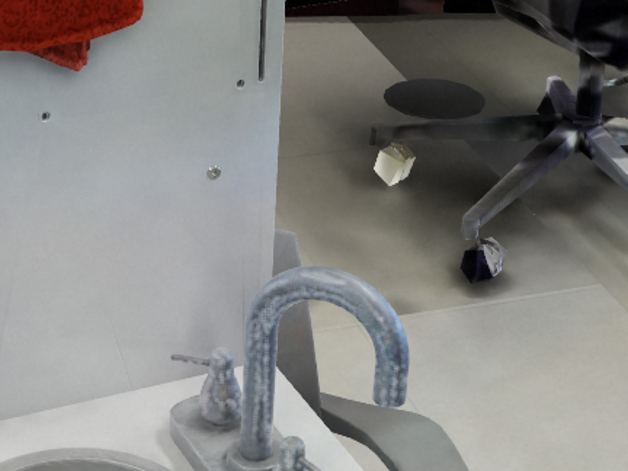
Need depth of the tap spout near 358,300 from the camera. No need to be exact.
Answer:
98 centimeters.
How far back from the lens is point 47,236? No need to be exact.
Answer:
107 centimeters.
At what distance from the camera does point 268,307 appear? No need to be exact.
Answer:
100 centimeters.
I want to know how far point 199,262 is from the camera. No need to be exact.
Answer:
113 centimeters.
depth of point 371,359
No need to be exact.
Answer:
278 centimeters.
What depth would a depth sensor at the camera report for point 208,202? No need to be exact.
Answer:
111 centimeters.
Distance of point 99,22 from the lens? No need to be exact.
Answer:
98 centimeters.
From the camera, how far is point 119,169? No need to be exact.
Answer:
107 centimeters.
